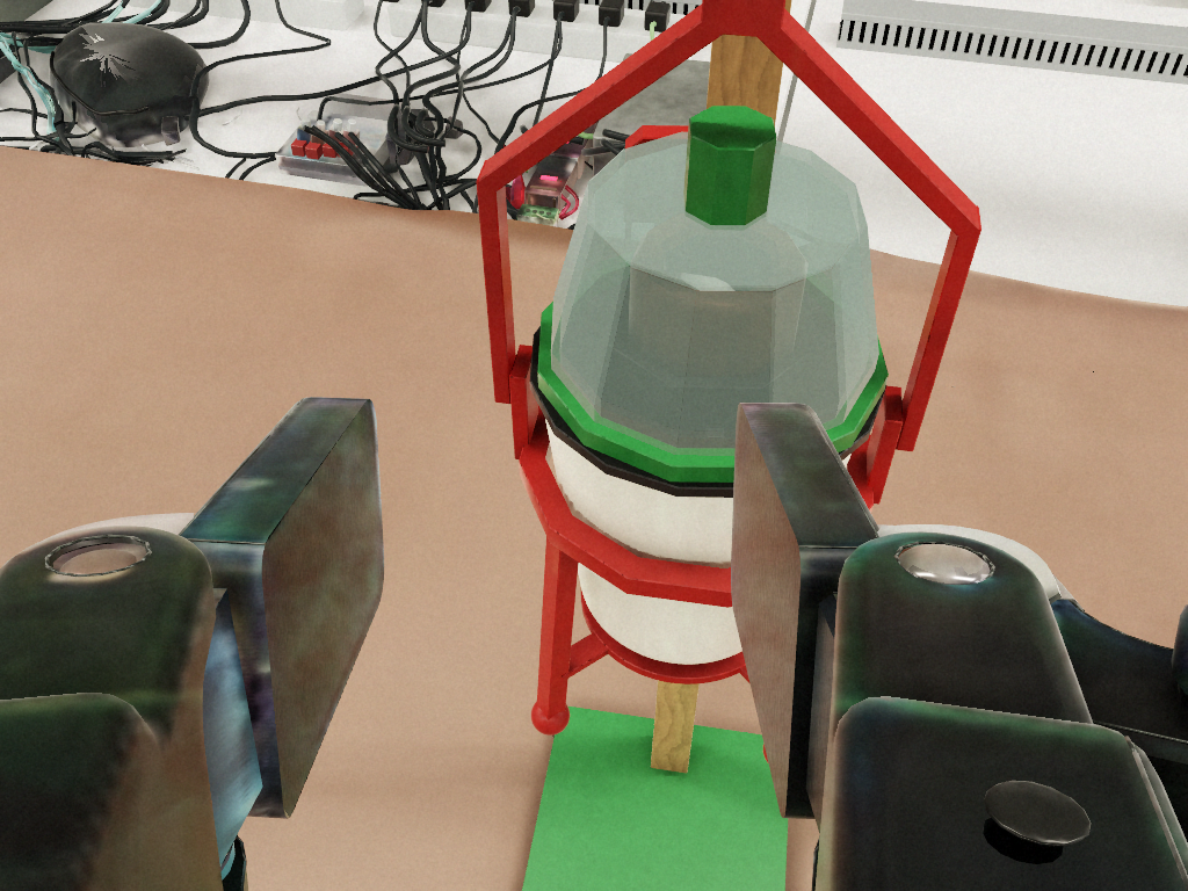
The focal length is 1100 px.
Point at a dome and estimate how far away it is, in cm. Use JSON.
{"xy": [698, 306], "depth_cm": 20.2}
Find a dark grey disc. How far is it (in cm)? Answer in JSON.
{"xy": [634, 475], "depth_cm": 22.4}
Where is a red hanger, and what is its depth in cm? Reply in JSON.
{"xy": [574, 118], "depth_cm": 20.7}
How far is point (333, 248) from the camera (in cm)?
94.0
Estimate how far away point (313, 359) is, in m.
0.843
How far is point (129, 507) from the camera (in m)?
0.739
